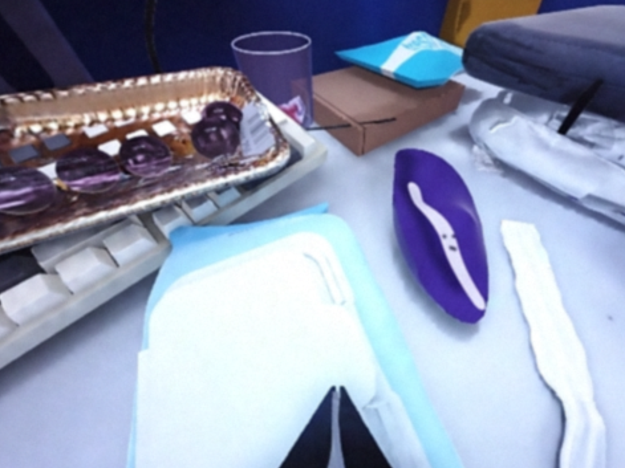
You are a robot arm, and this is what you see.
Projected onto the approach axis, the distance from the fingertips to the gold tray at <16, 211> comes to 5 centimetres.
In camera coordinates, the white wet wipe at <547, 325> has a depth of 16 centimetres.
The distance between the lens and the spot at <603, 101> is 20 centimetres.
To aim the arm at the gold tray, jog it 16 centimetres to the left and 6 centimetres up.
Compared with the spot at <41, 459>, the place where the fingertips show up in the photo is higher.
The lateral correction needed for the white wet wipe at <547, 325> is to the right.
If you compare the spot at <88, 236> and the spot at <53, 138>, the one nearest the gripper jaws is the spot at <88, 236>.
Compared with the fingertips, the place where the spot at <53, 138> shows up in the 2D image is higher.
